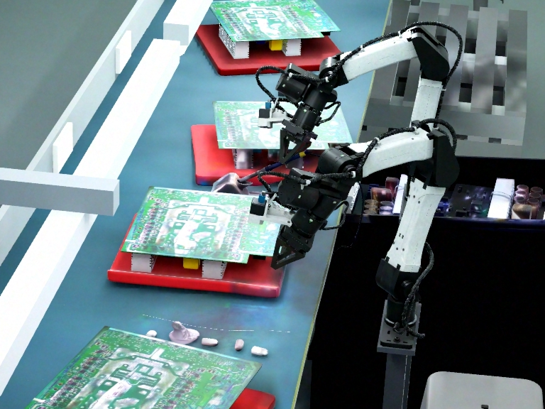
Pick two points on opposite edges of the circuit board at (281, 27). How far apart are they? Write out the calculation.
Actual size ≈ 35.5 cm
Edge pixels: (219, 30), (336, 25)
Apparent size = sqrt((336 - 219)^2 + (30 - 25)^2) = 117 px
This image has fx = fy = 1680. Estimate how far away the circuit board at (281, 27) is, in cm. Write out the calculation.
Distance from the camera = focal length * actual size / apparent size = 1680 * 35.5 / 117 = 509.7 cm
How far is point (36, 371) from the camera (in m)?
3.409
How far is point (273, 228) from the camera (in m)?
3.833
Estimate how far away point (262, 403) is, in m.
3.299
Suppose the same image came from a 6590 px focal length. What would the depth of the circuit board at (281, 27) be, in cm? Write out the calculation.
Distance from the camera = focal length * actual size / apparent size = 6590 * 35.5 / 117 = 1999.5 cm
